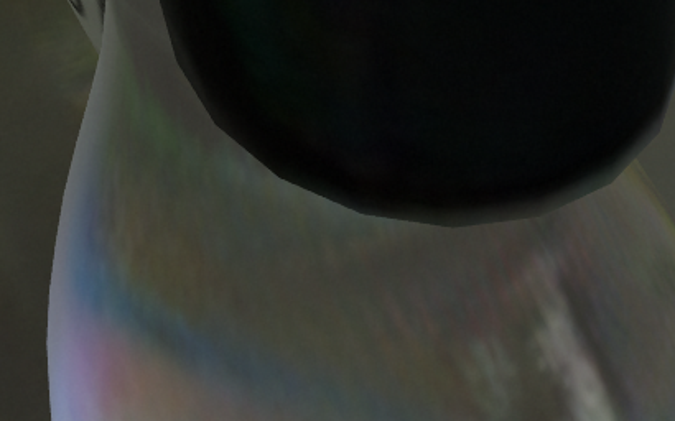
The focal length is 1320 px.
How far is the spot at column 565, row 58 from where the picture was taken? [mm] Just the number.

64

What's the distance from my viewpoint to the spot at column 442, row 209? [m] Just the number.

0.069

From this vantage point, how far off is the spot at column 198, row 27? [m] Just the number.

0.068

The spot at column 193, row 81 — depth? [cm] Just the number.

7.4

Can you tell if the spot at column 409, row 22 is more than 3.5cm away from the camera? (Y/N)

Y.

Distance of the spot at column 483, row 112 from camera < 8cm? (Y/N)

Y.

